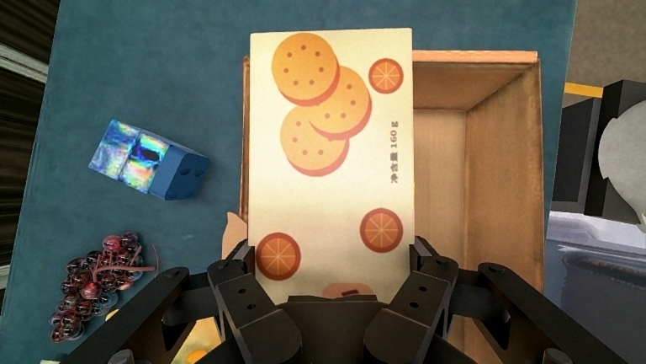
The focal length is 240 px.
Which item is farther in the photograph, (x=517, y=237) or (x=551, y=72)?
(x=551, y=72)

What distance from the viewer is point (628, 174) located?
0.28 m

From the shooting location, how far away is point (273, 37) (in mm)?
129

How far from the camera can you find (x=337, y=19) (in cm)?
33.4

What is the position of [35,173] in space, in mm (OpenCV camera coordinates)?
(-399, -11, 339)

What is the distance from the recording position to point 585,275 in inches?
15.83

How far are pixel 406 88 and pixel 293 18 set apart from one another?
0.946 ft

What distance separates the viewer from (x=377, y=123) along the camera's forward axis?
125 mm

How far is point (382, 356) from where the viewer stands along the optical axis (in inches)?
2.05

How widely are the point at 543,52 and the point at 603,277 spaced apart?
0.35 meters

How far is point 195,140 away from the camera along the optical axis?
13.14 inches

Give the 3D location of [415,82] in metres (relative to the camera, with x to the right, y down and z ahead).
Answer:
(0.095, -0.102, 0.251)

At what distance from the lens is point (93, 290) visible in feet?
0.97

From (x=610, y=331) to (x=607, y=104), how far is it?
12.82 inches

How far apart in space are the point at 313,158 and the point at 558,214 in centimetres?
83.7

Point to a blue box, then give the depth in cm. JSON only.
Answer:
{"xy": [114, 157], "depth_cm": 27.3}

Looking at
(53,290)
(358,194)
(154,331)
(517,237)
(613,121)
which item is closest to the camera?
(154,331)

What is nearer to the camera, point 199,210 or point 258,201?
point 258,201
